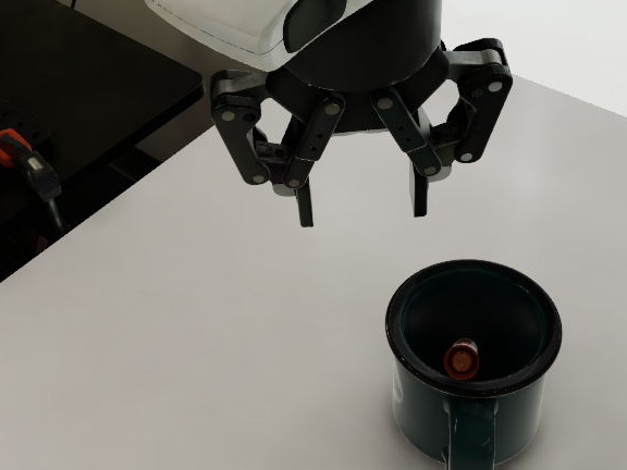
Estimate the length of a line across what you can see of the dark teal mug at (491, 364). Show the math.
Real size ≈ 9.4 cm
Opposite edges: (393, 364), (552, 364)
Size in pixels = 552 - 393 = 159 px
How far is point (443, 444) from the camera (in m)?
0.591
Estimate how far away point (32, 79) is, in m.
0.945
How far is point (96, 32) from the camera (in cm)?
98.8
